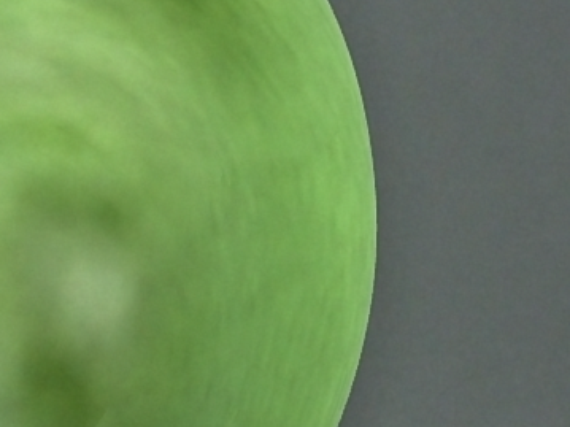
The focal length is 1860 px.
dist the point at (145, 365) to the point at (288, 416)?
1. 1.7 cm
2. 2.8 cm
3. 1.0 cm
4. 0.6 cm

2. 2.8 cm

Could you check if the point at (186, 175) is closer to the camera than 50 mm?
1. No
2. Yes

1. No

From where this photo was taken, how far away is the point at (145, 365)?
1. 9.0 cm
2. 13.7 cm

1. 9.0 cm

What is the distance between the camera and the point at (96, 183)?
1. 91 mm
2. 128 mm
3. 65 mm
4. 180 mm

1. 91 mm

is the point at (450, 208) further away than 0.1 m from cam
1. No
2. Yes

2. Yes

